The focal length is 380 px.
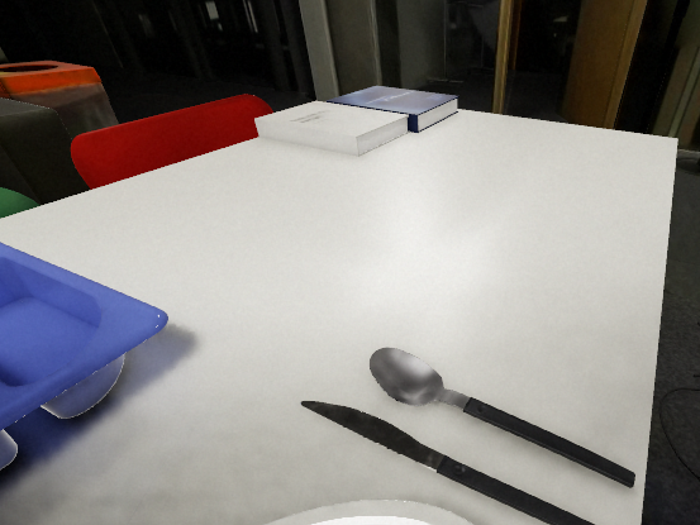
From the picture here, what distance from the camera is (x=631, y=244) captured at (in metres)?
0.389

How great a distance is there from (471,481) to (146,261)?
41.0 cm

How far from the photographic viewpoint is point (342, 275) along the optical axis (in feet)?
1.355

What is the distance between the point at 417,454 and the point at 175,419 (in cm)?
16.6

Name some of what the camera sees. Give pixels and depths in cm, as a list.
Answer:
- blue book (405, 100): 93.4 cm
- black handled knife (451, 471): 20.6 cm
- white book (343, 129): 75.6 cm

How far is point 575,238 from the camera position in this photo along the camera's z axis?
41.6 centimetres

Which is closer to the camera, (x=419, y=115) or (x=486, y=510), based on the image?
(x=486, y=510)

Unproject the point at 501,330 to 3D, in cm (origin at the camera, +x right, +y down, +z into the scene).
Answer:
(13.5, 5.9, 30.4)

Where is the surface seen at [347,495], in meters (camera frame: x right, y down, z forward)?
(0.002, 0.135, 0.212)

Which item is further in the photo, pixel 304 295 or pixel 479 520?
pixel 304 295

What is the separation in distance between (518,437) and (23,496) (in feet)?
0.950

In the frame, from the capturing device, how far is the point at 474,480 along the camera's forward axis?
0.197 m

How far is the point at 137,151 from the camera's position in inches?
36.07

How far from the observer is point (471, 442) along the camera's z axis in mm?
222

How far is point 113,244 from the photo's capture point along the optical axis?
0.526 meters

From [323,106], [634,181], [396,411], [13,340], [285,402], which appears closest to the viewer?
[396,411]

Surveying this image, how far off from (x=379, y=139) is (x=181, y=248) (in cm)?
42.3

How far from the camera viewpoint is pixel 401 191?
0.584m
